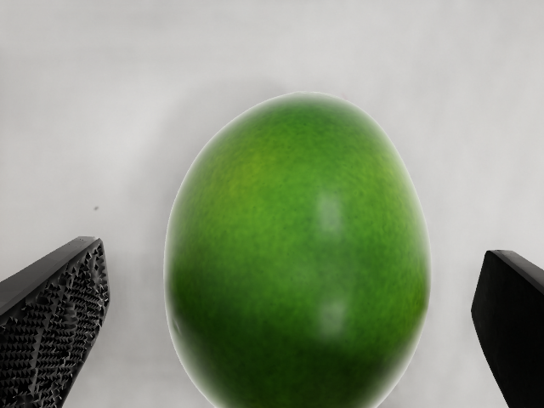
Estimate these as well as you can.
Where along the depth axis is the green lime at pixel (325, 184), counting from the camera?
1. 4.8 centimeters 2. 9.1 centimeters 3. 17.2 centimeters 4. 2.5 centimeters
2
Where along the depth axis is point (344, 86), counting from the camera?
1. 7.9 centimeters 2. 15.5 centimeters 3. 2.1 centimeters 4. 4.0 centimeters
2
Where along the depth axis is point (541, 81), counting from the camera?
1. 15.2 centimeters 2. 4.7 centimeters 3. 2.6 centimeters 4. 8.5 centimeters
1
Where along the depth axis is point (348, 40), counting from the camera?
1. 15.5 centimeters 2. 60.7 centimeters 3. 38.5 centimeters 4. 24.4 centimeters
1
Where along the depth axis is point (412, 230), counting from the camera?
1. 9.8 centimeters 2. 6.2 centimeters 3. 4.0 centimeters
1
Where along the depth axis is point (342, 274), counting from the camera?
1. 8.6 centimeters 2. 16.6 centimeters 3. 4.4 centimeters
1
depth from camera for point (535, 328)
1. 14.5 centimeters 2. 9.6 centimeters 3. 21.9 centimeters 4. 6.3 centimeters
2
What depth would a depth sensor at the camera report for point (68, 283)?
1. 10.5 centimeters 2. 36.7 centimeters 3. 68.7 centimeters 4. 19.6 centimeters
1
